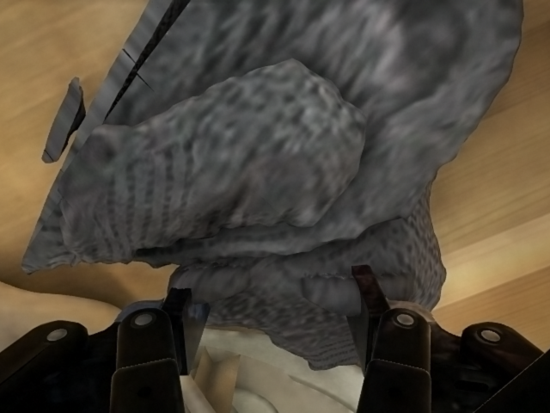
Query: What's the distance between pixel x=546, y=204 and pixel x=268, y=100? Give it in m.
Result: about 0.15 metres
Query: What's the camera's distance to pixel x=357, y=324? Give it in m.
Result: about 0.12 metres
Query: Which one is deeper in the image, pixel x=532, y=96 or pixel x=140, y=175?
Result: pixel x=532, y=96
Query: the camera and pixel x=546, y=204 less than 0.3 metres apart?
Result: yes
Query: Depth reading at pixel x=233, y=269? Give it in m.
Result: about 0.13 metres
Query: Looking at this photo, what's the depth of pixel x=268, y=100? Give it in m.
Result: about 0.09 metres
